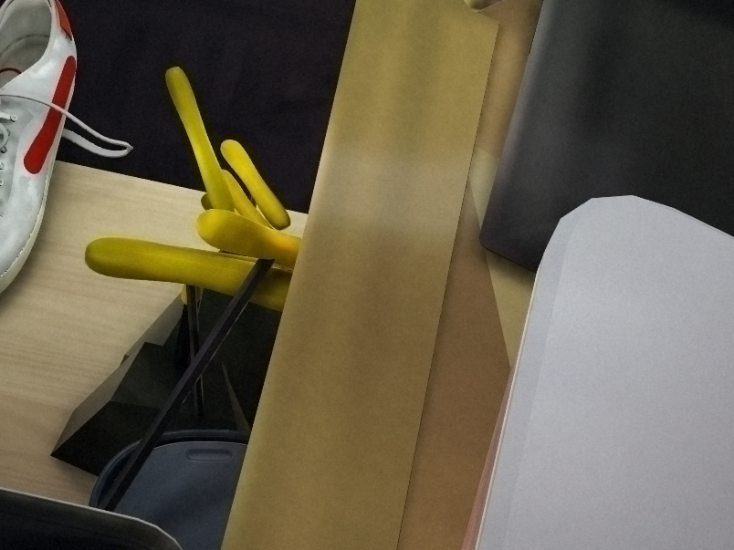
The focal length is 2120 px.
Question: camera to the yellow rod seen at <117, 258> distance pls
In centimeters, please.
Answer: 117.7

Question: Could you estimate how far the yellow rounded bar seen at <240, 162> is from the camera, in centimeters?
Answer: 134.7

Question: What depth would a depth sensor at the camera report for point <76, 479>, in centimeters?
Answer: 133.3

Question: Range to the yellow-handled utensil seen at <220, 223>, in centimeters?
Answer: 112.1

Question: From this vantage point, how far off is point <674, 144>, in centimeters?
Answer: 109.6

Question: Camera-to-point <428, 544> range, in centimeters?
Answer: 95.3

